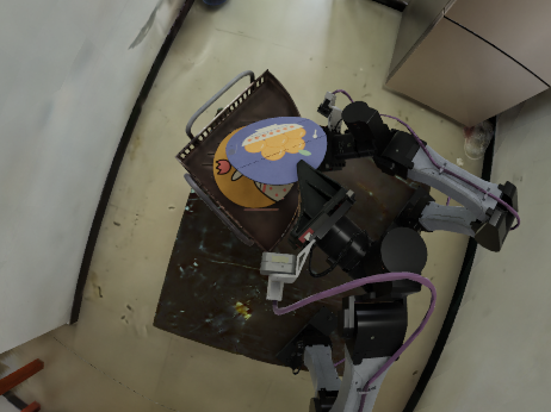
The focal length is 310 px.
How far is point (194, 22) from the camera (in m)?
1.75
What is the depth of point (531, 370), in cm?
72.2
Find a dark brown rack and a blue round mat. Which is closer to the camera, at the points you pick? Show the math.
Dark brown rack: pixel (253, 222), depth ~ 56.4 cm
Blue round mat: pixel (276, 161), depth ~ 45.3 cm
Comparison: 45.3 < 56.4
Answer: blue round mat
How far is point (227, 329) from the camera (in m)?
0.83
